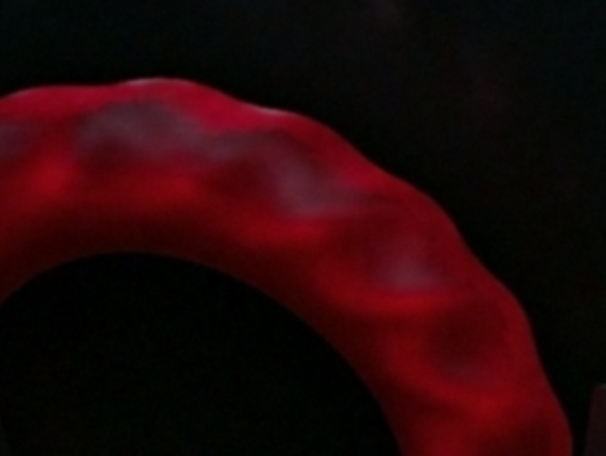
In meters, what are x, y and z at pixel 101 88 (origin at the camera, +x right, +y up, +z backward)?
(-0.019, 0.013, -0.127)

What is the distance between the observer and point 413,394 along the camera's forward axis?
124 mm

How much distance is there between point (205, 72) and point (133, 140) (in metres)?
0.017

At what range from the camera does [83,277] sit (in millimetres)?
142

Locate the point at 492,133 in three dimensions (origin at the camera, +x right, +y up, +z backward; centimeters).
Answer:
(1.9, 1.0, -13.5)

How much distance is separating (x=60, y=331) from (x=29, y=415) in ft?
0.034

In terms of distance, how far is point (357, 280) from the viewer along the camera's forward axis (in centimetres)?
12.2

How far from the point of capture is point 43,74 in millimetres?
139

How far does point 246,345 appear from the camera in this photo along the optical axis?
142mm

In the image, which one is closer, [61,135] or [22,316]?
[61,135]

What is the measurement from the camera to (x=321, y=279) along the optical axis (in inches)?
4.83

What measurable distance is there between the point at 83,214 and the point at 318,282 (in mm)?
23

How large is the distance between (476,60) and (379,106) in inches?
0.43

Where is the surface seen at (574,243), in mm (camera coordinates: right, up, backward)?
(28, -2, -136)

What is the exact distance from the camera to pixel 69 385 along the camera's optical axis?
145mm

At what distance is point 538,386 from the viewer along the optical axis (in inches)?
4.96

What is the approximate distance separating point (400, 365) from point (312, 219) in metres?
0.016

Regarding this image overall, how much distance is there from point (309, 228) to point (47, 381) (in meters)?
0.041

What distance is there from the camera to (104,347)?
14.4cm
